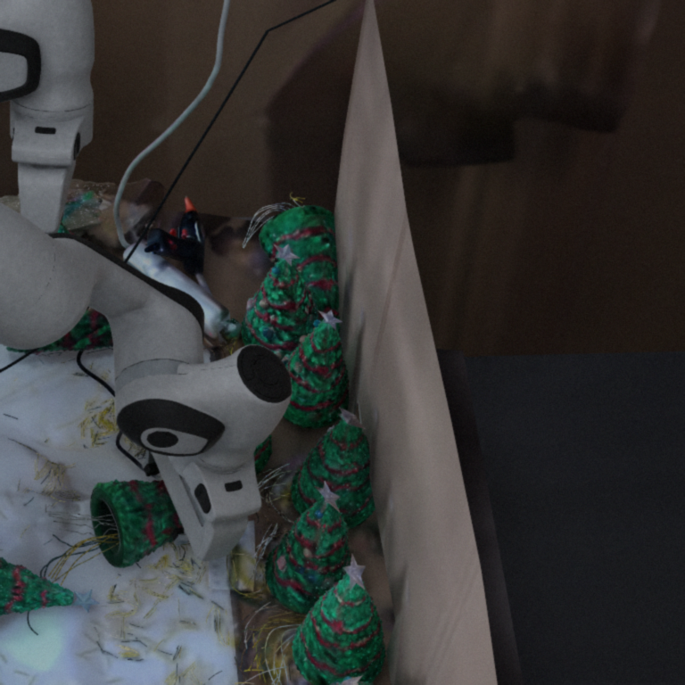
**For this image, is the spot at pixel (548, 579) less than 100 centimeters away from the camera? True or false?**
false

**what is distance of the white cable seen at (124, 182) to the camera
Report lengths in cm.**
approximately 212 centimeters

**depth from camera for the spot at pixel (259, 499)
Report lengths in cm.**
approximately 182 centimeters

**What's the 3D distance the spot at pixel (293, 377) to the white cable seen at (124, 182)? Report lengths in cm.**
approximately 35 centimeters

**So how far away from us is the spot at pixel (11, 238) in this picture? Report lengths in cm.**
approximately 148 centimeters

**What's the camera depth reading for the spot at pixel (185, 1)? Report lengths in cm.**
approximately 232 centimeters

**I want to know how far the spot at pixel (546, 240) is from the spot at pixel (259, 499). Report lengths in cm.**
approximately 114 centimeters

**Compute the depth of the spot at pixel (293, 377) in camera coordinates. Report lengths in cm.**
approximately 202 centimeters

